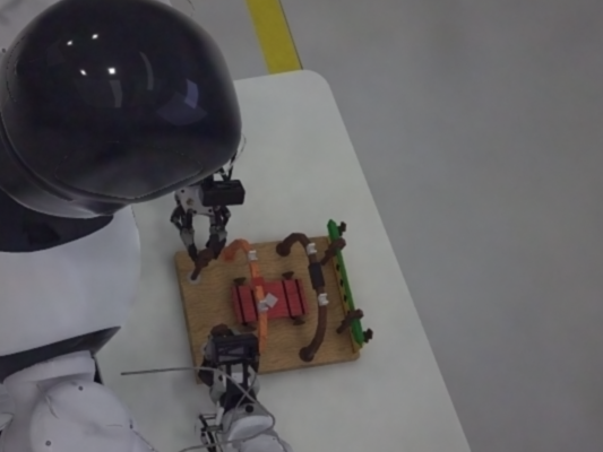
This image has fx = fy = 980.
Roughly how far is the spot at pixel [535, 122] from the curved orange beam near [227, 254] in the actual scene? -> 1.52 meters
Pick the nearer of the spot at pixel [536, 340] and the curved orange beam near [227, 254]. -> The curved orange beam near [227, 254]
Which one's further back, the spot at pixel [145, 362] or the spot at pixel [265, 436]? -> The spot at pixel [145, 362]
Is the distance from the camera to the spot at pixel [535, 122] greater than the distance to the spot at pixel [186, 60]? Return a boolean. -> True
